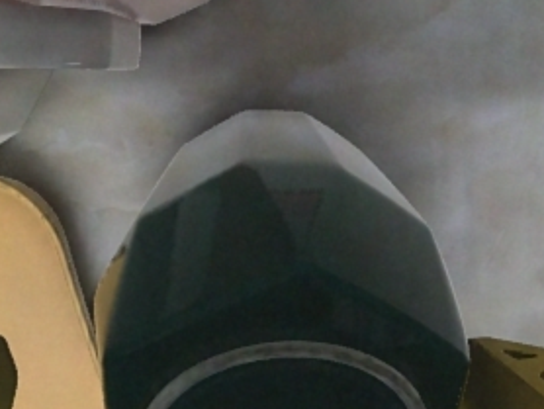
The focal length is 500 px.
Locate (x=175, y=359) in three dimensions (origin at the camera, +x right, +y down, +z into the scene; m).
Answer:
(-0.013, 0.022, 0.067)

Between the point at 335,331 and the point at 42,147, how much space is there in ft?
0.464

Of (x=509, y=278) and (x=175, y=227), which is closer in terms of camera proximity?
(x=175, y=227)

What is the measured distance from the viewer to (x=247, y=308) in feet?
0.217

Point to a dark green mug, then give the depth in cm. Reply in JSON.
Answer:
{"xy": [237, 298], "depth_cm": 6.6}

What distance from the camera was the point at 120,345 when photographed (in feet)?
0.226

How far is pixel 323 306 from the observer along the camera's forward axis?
6.6 cm

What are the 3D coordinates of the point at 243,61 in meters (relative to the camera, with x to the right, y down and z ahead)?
(-0.009, -0.047, 0.163)

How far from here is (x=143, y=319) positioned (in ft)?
0.231

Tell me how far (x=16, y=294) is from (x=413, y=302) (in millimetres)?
164

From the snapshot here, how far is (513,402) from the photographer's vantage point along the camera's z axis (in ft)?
0.245

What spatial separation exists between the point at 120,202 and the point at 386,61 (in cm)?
10.5

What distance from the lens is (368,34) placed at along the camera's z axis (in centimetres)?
16.1

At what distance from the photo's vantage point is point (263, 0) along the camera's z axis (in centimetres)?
15.7

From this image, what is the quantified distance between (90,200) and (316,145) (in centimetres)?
9.9

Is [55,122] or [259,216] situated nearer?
[259,216]

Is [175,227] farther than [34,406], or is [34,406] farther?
[34,406]

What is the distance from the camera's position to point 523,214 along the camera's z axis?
18.1 cm
